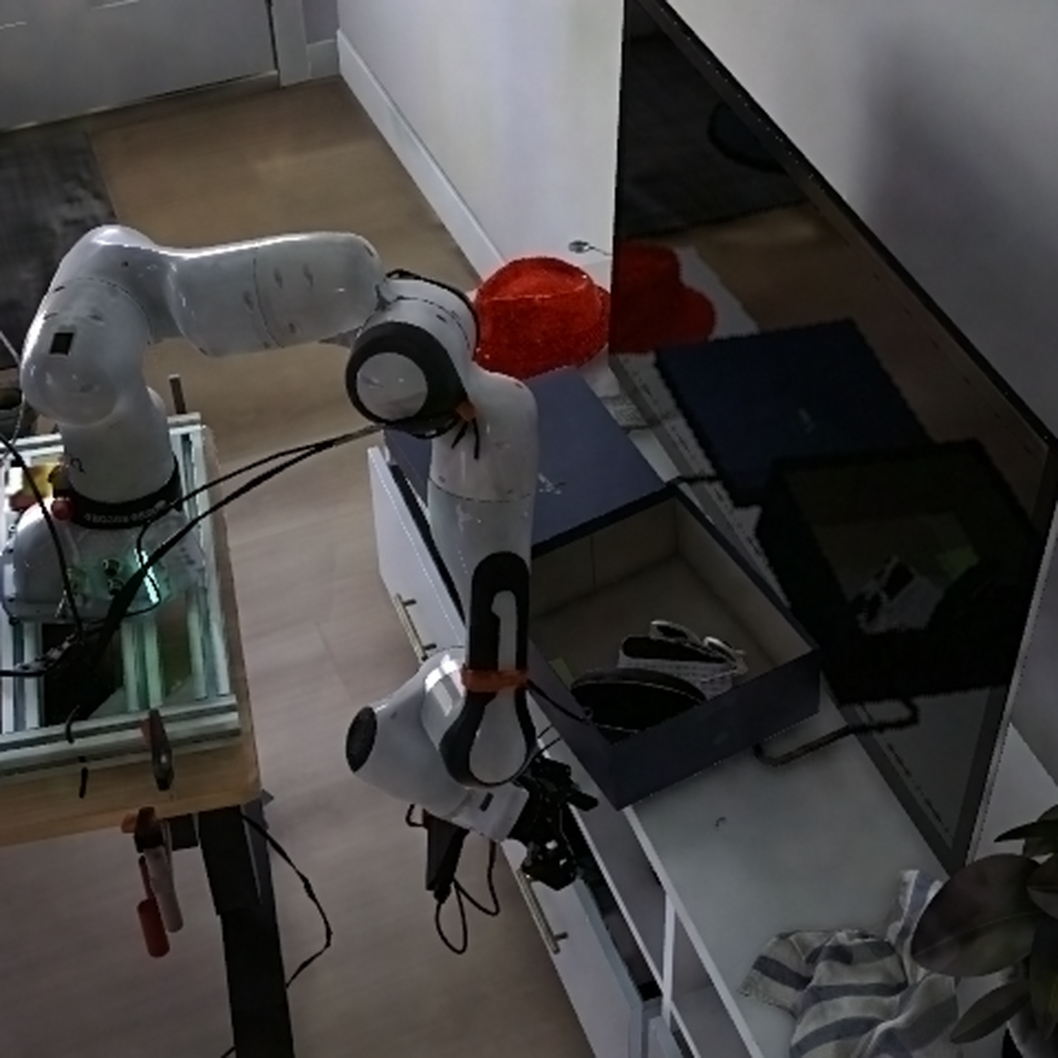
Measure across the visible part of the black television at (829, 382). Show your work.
Physical span ~ 87.1 cm
Edge pixels: (703, 39), (987, 808)
Span in the image = sqrt((987 - 703)**2 + (808 - 39)**2) = 820 px
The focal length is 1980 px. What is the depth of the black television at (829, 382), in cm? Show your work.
Distance = focal length * physical span / span in the image = 1980 * 87.1 / 820 = 210.3 cm
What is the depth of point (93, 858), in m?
2.861
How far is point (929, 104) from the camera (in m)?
2.171
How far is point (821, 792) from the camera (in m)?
2.188
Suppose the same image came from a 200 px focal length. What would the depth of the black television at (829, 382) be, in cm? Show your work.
Distance = focal length * physical span / span in the image = 200 * 87.1 / 820 = 21.2 cm
